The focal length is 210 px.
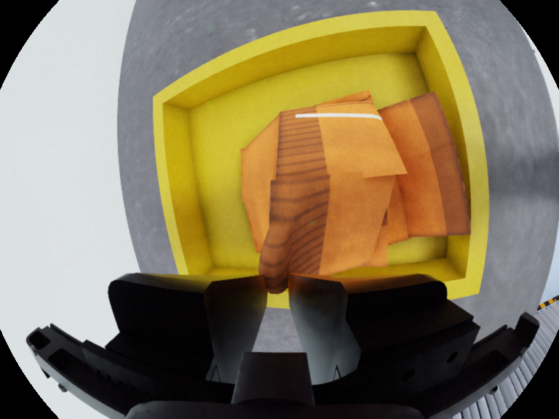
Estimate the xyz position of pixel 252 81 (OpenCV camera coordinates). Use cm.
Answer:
(-3.3, -15.8, 22.5)

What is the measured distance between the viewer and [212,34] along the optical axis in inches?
9.47

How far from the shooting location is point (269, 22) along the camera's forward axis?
0.209m

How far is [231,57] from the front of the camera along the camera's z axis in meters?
0.178

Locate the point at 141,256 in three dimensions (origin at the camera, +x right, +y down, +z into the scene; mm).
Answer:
(-301, 103, 382)

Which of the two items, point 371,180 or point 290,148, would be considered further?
point 290,148

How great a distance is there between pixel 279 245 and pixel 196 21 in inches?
16.17

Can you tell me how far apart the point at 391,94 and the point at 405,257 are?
0.178 metres

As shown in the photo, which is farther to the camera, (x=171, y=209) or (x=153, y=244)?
(x=153, y=244)

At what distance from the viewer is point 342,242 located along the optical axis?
13.7 centimetres

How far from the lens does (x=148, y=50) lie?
0.296 m

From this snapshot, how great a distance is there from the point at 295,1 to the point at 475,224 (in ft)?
1.127

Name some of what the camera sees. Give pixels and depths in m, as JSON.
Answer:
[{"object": "orange garment", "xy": [316, 164], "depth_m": 0.126}]

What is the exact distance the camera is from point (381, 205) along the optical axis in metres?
0.131

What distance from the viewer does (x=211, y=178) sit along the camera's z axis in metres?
0.272

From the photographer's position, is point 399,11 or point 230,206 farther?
point 230,206

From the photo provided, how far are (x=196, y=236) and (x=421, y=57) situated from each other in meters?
0.356

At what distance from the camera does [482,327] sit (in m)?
0.167
